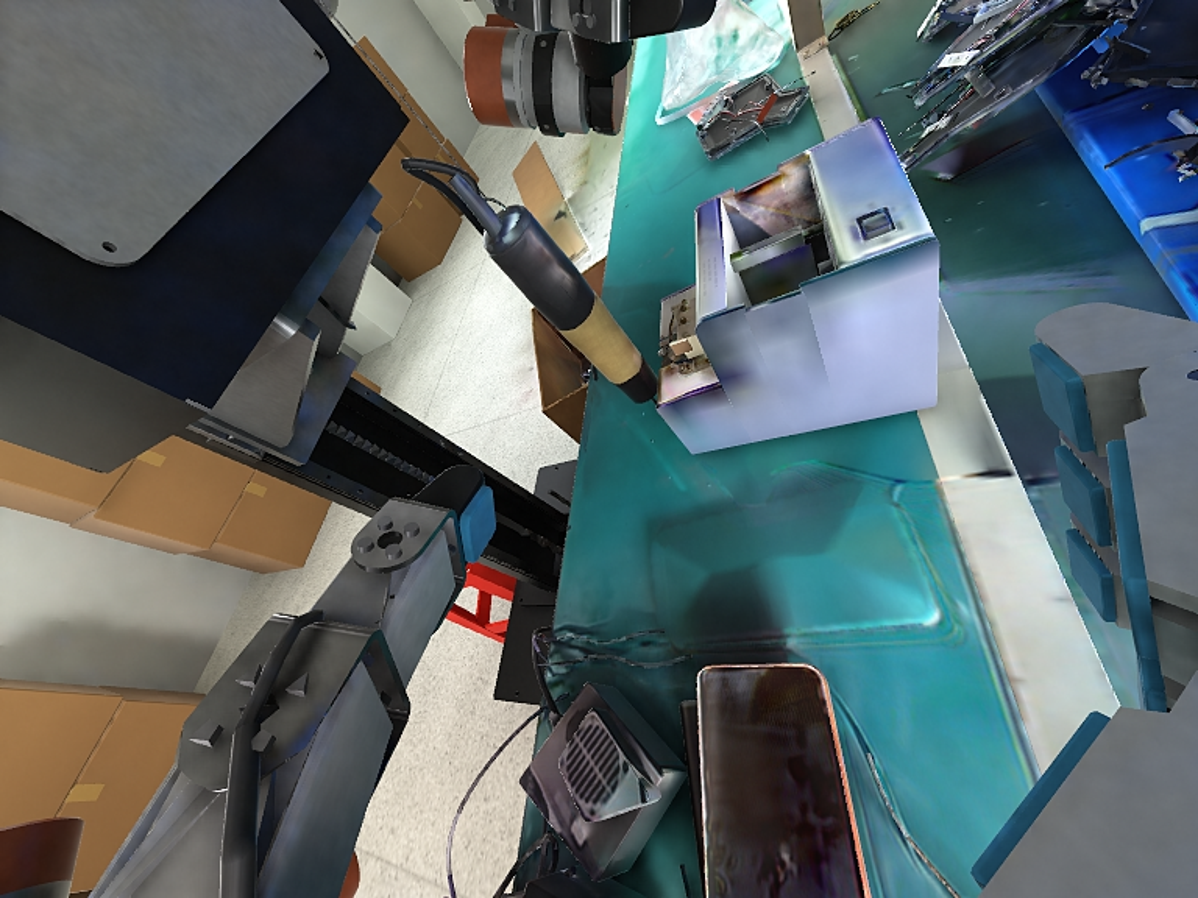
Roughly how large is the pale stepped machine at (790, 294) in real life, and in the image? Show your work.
Physical size ~ 18.8 cm
Endpoints: (767, 176), (818, 430)
Size in pixels = sqrt((818 - 767)**2 + (430 - 176)**2) = 259 px
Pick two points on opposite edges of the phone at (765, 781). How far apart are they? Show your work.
Physical size ~ 7.6 cm
Endpoints: (700, 785), (846, 778)
Size in pixels = sqrt((846 - 700)**2 + (785 - 778)**2) = 146 px
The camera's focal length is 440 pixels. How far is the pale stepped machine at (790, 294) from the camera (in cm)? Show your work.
Distance = focal length * physical size / size in pixels = 440 * 18.8 / 259 = 31.9 cm
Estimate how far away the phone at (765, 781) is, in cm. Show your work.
Distance = focal length * physical size / size in pixels = 440 * 7.6 / 146 = 22.9 cm
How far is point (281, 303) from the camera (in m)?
0.25
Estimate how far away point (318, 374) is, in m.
0.48
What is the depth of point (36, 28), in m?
0.19
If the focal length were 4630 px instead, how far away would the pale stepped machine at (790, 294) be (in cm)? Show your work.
Distance = focal length * physical size / size in pixels = 4630 * 18.8 / 259 = 336.1 cm
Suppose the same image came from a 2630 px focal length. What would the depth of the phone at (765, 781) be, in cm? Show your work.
Distance = focal length * physical size / size in pixels = 2630 * 7.6 / 146 = 136.9 cm
